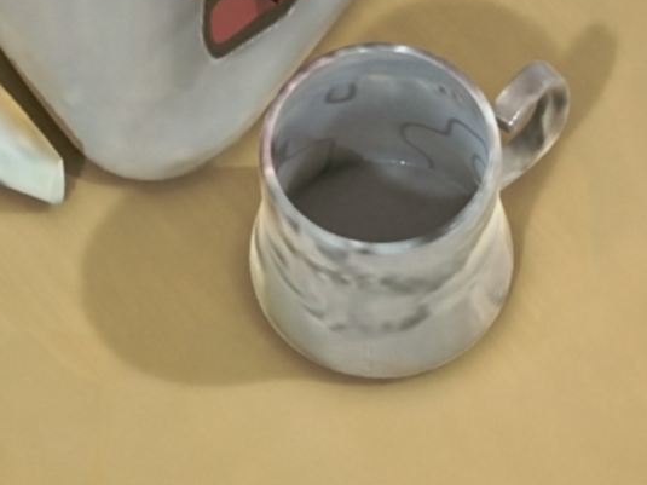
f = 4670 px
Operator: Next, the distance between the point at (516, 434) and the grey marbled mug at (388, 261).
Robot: 0.11 m.
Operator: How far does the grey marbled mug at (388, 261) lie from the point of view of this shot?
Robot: 1.81 m.
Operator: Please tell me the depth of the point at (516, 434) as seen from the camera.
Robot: 1.88 m.
